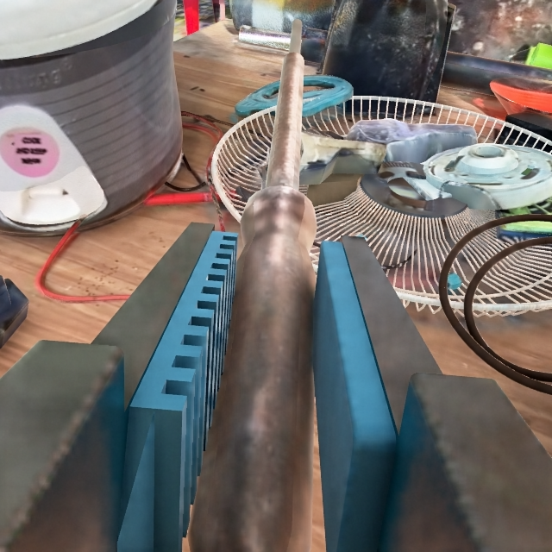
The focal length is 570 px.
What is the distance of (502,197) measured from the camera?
0.45m

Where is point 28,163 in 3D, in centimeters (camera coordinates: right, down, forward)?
(-15.7, -7.1, 35.7)

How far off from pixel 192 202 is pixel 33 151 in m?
0.14

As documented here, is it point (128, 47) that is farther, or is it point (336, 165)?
point (336, 165)

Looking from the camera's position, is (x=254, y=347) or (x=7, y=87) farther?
(x=7, y=87)

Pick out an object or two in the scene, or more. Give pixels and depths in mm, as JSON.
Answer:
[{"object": "pale round slotted disc", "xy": [492, 183], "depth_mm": 457}, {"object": "white wire fan guard", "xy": [383, 194], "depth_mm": 458}]

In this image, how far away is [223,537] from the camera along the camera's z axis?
6.3 centimetres

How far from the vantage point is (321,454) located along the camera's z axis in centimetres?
6.0

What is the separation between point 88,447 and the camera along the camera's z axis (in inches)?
1.25

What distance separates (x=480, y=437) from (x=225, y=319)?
4.6 centimetres

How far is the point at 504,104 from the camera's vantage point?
633 millimetres

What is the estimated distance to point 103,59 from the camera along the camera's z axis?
328 millimetres

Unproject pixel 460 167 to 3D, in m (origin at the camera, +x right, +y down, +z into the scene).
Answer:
(0.160, -0.094, 0.491)

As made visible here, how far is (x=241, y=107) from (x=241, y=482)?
55.3 cm

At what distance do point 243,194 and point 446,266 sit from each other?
179 millimetres

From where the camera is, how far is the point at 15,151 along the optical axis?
0.35m

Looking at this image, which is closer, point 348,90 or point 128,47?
point 128,47

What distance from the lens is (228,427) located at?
7.1cm
